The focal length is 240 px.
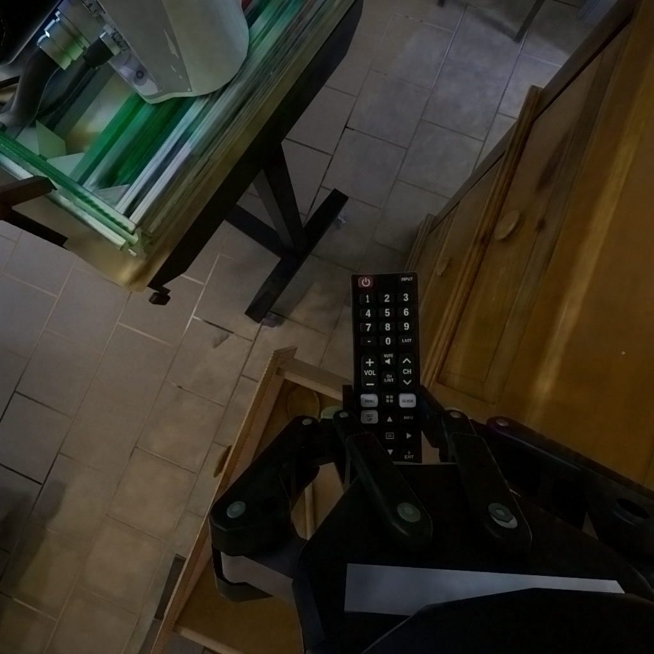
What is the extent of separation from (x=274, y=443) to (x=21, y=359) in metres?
1.702

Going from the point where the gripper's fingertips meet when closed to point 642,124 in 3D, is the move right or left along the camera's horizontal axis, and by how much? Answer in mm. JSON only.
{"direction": "right", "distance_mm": 207}

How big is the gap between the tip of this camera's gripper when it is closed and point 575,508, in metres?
0.096

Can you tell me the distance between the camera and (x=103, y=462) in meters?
1.044

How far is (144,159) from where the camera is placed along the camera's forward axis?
12.49 inches

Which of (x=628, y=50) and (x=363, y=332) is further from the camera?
(x=628, y=50)

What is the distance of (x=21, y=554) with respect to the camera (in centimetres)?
102.9

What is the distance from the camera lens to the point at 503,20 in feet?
3.679

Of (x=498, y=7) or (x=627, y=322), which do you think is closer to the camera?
(x=627, y=322)

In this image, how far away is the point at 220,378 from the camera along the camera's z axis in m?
1.052

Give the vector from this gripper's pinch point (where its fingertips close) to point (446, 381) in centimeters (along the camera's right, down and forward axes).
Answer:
(16.6, 4.4, 23.6)

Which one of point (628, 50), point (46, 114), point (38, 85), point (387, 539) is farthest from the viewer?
point (46, 114)

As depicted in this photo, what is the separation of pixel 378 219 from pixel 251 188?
60.9 centimetres

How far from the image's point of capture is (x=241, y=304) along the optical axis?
107.1 centimetres

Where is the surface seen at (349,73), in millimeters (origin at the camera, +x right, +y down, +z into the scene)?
(108, -1211, 1129)

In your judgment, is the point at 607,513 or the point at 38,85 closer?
the point at 607,513

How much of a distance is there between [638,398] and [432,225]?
91.3 centimetres

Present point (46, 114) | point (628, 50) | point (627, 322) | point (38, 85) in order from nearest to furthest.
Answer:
point (627, 322) < point (628, 50) < point (38, 85) < point (46, 114)

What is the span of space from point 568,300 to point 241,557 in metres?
0.252

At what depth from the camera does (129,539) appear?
1018mm

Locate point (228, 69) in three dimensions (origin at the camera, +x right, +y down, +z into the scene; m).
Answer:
(-0.116, -0.305, 0.281)

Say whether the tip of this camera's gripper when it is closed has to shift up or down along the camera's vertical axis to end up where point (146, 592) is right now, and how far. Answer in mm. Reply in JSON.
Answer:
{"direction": "down", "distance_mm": 1074}

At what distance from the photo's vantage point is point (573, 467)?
82 mm

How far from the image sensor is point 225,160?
33.4 centimetres

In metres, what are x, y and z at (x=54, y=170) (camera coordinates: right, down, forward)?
(-0.333, -0.191, 0.290)

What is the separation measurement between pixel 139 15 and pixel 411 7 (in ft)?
5.434

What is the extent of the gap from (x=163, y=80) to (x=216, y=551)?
43.2 centimetres
